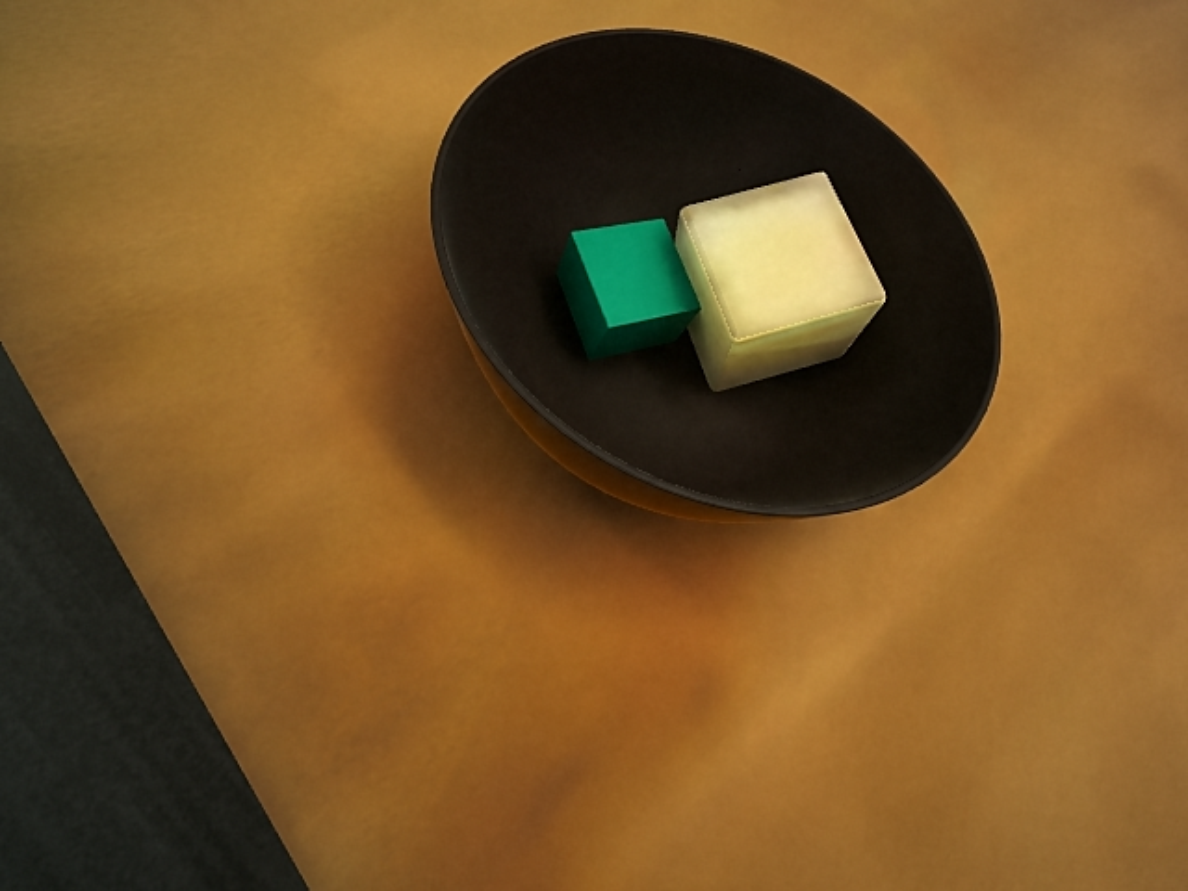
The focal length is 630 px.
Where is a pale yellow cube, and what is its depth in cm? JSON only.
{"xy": [776, 299], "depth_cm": 19.9}
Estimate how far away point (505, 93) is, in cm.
19.1
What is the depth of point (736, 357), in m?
0.207
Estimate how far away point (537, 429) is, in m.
0.158
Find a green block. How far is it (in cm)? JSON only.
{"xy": [617, 286], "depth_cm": 21.0}
